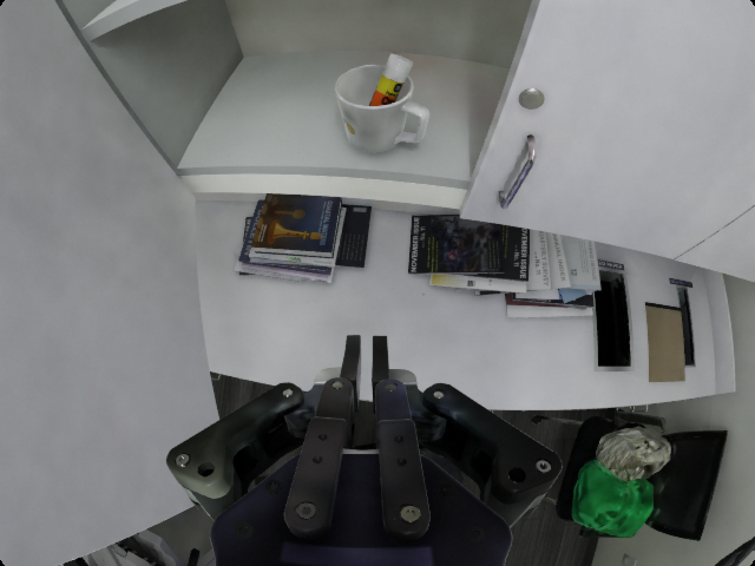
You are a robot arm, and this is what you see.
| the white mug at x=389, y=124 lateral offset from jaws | 2.0 cm right |
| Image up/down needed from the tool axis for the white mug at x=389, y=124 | up |
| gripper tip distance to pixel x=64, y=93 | 35.1 cm |
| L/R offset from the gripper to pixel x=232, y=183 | 21.7 cm left |
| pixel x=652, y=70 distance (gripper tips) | 32.1 cm |
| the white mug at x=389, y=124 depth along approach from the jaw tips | 25.4 cm |
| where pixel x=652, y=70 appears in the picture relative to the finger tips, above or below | above |
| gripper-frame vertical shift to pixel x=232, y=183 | 7.1 cm up |
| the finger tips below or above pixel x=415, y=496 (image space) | above |
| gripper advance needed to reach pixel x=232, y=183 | 33.0 cm |
